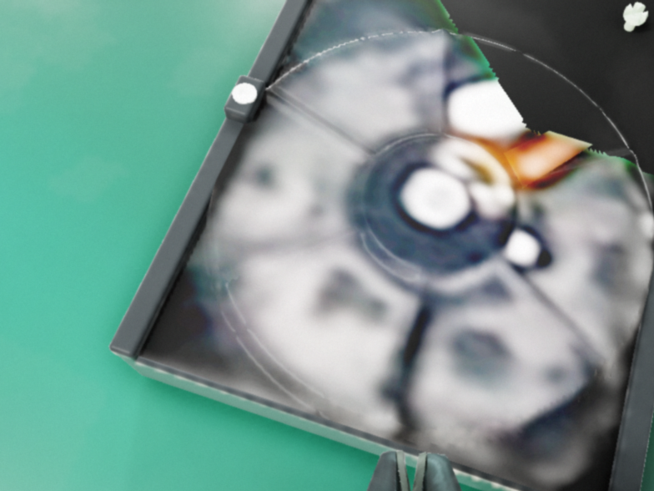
lateral correction for the spot at pixel [208, 13]:
54 millimeters left
lateral correction for the spot at pixel [632, 17]:
54 millimeters right
the spot at pixel [632, 17] along-axis offset from the jaw tips:
103 millimeters
tool tip to the spot at pixel [208, 13] along axis:
129 millimeters
